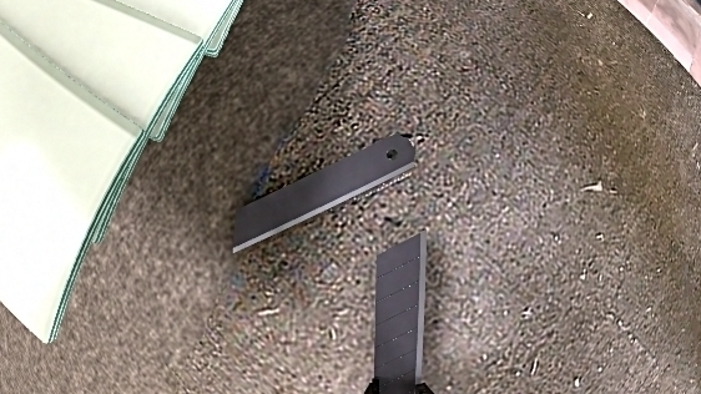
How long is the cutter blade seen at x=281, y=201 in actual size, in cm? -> About 9.3 cm.
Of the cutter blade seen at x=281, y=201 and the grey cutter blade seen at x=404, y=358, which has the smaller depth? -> That would be the grey cutter blade.
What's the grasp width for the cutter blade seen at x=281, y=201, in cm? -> I'd put it at 1.8 cm.
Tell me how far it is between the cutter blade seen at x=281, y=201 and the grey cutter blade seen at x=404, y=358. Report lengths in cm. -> Looks like 8.6 cm.
